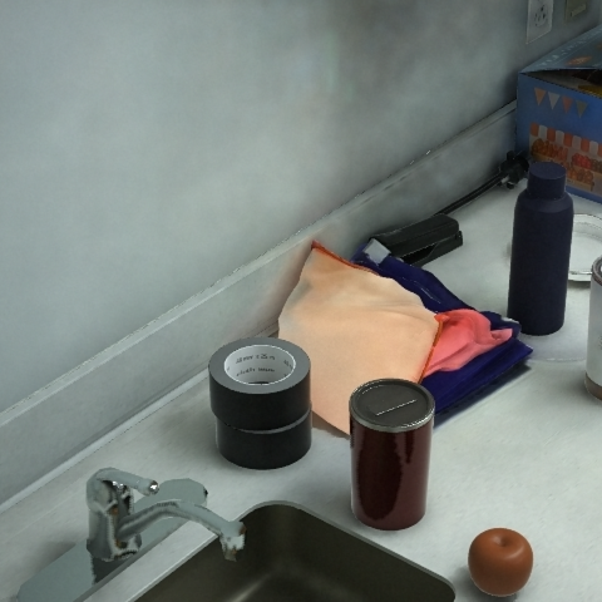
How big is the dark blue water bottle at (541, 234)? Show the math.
Physical size ≈ 22.3 cm
Endpoints: (533, 335), (548, 162)
Apparent size = √((548 − 533)² + (335 − 162)²) = 174 px
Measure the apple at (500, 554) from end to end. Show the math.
Physical size ≈ 6.6 cm
Endpoints: (500, 528), (500, 595)
Apparent size = 595 − 528 = 67 px
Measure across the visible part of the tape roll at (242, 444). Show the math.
Physical size ≈ 10.7 cm
Endpoints: (217, 446), (312, 434)
Apparent size = √((312 − 217)² + (446 − 434)²) = 96 px
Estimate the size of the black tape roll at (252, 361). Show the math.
Physical size ≈ 11.1 cm
Endpoints: (209, 384), (310, 384)
Apparent size = 310 − 209 = 101 px
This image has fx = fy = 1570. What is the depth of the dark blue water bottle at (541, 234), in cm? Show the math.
Depth = focal length × physical size ÷ apparent size = 1570 × 22.3 ÷ 174 = 201.2 cm
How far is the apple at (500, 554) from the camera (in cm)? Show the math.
Depth = focal length × physical size ÷ apparent size = 1570 × 6.6 ÷ 67 = 154.7 cm
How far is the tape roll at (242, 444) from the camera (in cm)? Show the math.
Depth = focal length × physical size ÷ apparent size = 1570 × 10.7 ÷ 96 = 175.0 cm
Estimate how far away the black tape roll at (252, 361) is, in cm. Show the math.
Depth = focal length × physical size ÷ apparent size = 1570 × 11.1 ÷ 101 = 172.5 cm
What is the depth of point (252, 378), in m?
1.782
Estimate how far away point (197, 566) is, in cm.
167.2
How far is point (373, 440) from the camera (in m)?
1.581
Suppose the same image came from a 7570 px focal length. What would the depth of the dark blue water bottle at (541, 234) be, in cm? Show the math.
Depth = focal length × physical size ÷ apparent size = 7570 × 22.3 ÷ 174 = 970.2 cm
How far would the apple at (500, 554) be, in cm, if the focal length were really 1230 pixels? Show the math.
Depth = focal length × physical size ÷ apparent size = 1230 × 6.6 ÷ 67 = 121.2 cm
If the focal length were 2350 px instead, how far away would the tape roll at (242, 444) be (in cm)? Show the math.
Depth = focal length × physical size ÷ apparent size = 2350 × 10.7 ÷ 96 = 261.9 cm
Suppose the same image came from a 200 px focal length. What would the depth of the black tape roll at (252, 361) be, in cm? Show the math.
Depth = focal length × physical size ÷ apparent size = 200 × 11.1 ÷ 101 = 22.0 cm
